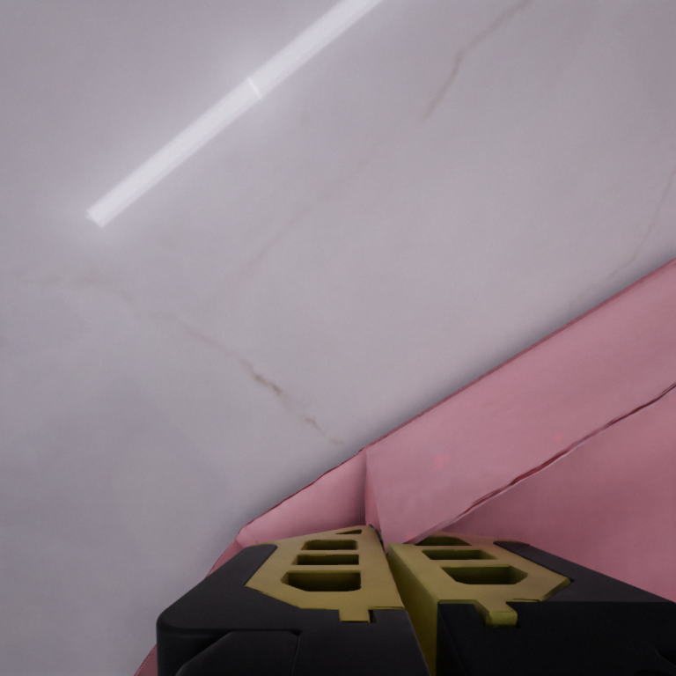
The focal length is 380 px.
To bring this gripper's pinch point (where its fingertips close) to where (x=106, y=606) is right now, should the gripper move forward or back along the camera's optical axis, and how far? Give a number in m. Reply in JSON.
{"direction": "forward", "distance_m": 0.026}

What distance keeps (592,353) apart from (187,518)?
0.401 feet

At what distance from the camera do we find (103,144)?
94 mm

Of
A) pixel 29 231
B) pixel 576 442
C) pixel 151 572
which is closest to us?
pixel 576 442

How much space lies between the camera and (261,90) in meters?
0.091

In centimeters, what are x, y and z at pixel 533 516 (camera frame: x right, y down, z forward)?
(5.9, 5.4, 11.3)

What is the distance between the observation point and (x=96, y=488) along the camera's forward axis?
0.116 meters

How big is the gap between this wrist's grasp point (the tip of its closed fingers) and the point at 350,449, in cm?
2.5

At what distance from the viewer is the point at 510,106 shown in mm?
93

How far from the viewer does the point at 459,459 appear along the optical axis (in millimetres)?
81

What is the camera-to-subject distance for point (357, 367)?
10.8cm

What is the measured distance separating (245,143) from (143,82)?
0.027 m

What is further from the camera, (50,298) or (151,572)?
(151,572)

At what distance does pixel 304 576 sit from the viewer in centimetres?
5.4

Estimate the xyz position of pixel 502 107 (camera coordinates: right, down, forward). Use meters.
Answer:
(0.040, -0.057, 0.093)

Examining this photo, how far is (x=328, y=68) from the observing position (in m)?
0.090

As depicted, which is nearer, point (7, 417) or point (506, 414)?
point (506, 414)

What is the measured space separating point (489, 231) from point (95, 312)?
0.109 metres

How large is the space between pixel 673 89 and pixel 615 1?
2.5cm

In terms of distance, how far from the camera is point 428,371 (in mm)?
108

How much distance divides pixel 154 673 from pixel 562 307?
0.137m

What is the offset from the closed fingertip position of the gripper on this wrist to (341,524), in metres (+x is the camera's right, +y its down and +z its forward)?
(-0.008, 0.002, 0.012)

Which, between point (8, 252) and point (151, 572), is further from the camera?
point (151, 572)

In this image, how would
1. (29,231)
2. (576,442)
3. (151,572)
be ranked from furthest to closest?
1. (151,572)
2. (29,231)
3. (576,442)

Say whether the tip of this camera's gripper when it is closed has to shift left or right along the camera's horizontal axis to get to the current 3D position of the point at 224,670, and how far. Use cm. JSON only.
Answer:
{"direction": "left", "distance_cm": 1.8}

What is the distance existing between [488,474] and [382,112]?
0.086 meters

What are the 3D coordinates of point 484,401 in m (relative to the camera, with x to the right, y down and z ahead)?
(0.037, 0.016, 0.094)
